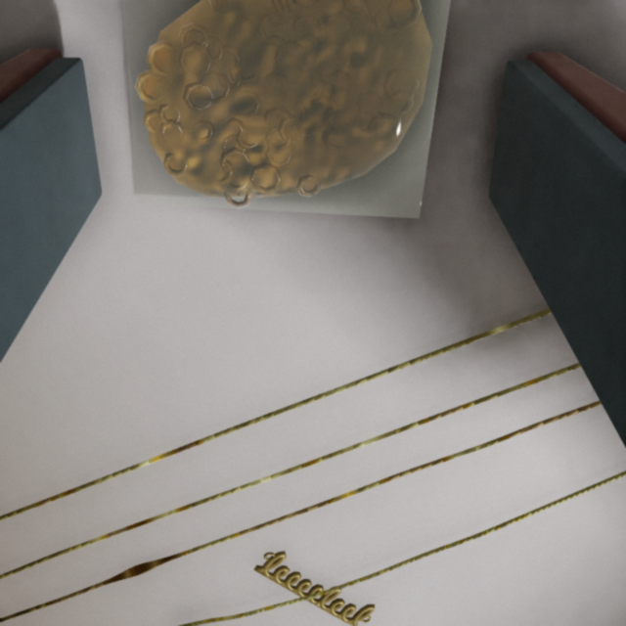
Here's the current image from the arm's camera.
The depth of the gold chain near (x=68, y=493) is 149 millimeters.
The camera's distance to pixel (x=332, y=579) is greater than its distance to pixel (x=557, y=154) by 86 millimeters.
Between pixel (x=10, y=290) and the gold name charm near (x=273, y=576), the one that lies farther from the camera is the gold name charm near (x=273, y=576).
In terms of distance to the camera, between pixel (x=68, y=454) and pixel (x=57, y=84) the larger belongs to pixel (x=68, y=454).
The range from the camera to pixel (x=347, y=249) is 124 millimeters.
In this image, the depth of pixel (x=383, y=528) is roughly 157 millimeters.
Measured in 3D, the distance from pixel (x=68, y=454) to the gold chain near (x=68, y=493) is 9 millimeters.
